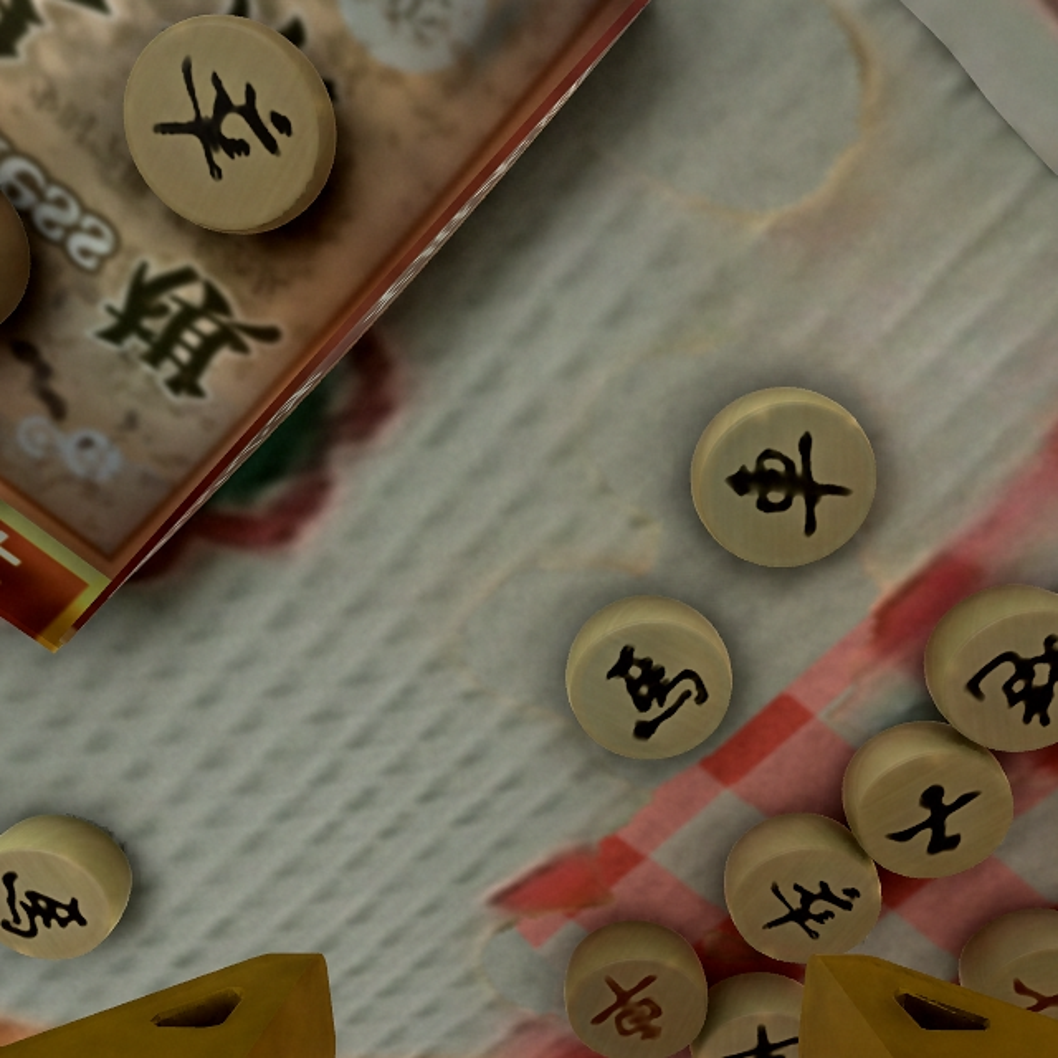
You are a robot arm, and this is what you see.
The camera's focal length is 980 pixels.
What's the z-distance of the black soldier at pixel column 776, row 898 from the camera? Round it.
17 centimetres
Is the black horse at pixel column 624, row 660's width bigger than 1 centimetre?
Yes
the black chariot at pixel column 769, row 443, width
Round it.
3 centimetres
